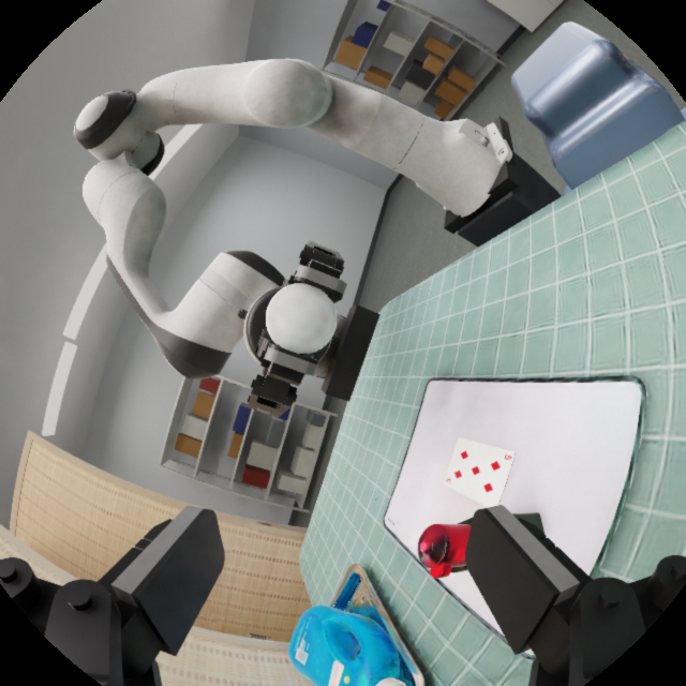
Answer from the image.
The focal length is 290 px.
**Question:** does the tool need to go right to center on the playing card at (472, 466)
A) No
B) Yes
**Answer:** B)

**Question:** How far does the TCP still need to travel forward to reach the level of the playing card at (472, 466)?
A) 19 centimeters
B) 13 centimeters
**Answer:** A)

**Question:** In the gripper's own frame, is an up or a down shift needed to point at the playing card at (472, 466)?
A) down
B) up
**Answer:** A)

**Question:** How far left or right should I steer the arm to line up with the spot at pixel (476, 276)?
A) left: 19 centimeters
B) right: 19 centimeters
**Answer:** B)

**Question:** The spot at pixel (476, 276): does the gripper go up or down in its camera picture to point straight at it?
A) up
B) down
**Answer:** A)

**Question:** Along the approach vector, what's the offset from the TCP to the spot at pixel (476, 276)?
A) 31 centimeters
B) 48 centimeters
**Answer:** A)

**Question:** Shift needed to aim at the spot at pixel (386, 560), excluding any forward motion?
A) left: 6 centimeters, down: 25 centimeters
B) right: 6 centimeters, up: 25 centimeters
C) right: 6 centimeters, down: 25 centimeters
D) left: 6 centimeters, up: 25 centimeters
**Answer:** C)

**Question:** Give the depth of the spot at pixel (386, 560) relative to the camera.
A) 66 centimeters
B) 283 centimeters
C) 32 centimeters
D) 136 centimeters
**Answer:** C)

